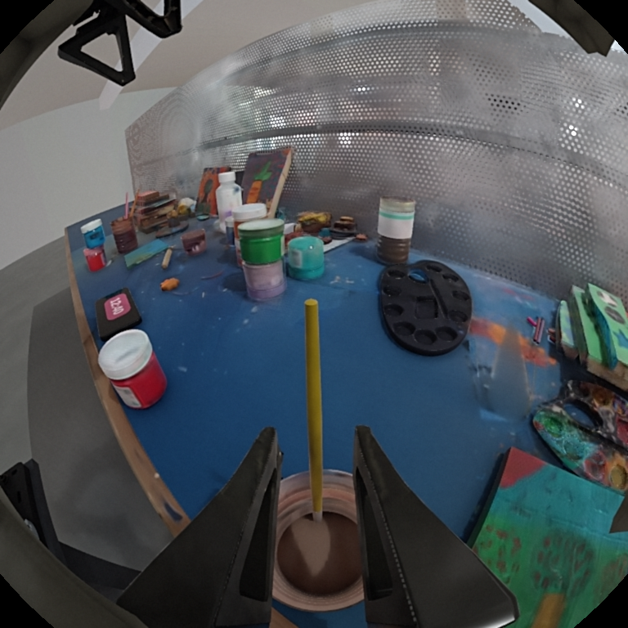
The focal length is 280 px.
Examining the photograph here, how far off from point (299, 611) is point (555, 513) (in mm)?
193

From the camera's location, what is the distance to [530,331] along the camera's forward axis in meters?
0.316

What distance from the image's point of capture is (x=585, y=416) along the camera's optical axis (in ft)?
0.622

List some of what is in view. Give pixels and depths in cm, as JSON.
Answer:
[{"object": "green paint jar", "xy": [258, 252], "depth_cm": 36.0}, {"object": "black palette", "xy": [432, 326], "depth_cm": 32.2}, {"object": "brown white jar", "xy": [400, 207], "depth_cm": 43.3}]

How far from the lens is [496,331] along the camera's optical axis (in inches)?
12.68

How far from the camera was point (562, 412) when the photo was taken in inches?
7.58

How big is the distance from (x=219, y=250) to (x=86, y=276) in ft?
1.212

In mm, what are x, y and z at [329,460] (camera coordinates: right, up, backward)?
(13, -116, -201)

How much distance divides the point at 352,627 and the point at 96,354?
41.6cm

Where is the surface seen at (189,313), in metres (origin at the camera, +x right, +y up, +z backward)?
(-0.181, 0.001, -0.381)

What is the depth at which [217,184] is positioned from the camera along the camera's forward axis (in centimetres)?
84.6

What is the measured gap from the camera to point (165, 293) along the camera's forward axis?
43.5 centimetres

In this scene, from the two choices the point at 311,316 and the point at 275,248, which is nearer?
the point at 311,316

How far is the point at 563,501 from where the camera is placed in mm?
119

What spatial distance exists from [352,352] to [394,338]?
0.052 metres

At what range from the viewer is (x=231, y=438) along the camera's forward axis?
0.218 metres

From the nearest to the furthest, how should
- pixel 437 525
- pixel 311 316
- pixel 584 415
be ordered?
pixel 437 525
pixel 311 316
pixel 584 415
